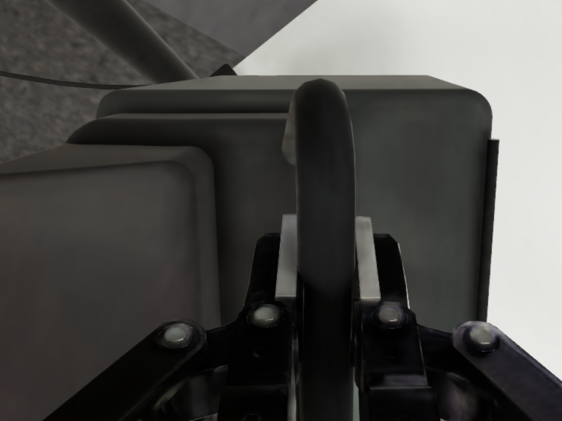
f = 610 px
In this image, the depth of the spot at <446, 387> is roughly 12.3 centimetres.
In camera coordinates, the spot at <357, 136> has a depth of 26.6 centimetres.
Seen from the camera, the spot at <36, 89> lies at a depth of 146.3 centimetres.
